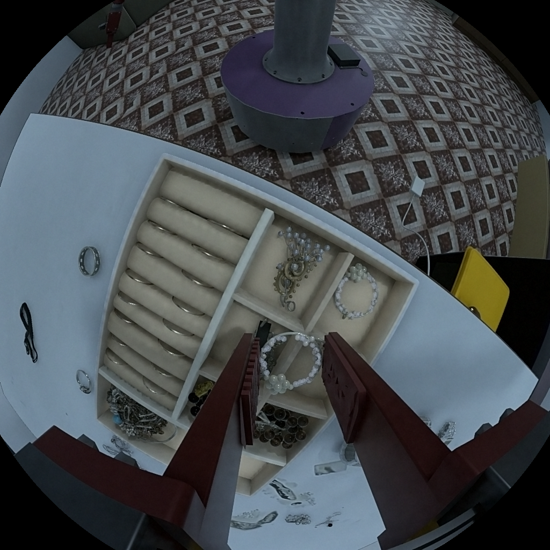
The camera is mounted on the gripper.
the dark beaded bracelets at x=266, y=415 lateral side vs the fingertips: left
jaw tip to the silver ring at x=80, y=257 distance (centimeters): 16.3
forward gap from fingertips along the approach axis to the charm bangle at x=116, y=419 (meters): 0.019
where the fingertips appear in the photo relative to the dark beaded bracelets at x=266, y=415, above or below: above
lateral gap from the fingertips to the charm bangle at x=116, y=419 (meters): left by 0.135
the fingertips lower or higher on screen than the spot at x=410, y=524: higher
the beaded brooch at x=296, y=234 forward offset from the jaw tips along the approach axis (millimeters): 26
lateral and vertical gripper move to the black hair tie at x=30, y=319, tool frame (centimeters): left by 27.9, down by 1.7
